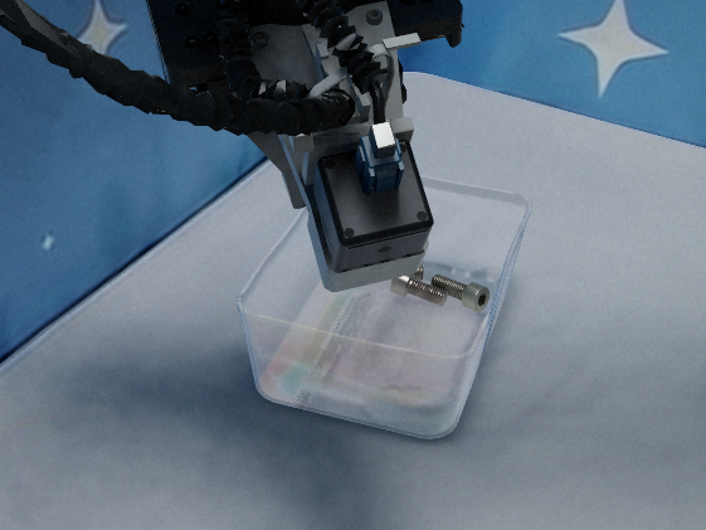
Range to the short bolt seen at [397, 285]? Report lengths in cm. 58.5
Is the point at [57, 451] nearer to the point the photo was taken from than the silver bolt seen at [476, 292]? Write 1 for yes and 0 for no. 1
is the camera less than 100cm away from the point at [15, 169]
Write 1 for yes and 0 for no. 1
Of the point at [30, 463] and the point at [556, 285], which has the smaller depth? point at [30, 463]
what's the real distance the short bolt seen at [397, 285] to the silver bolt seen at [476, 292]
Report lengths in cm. 3.9
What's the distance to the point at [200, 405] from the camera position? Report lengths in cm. 52.5
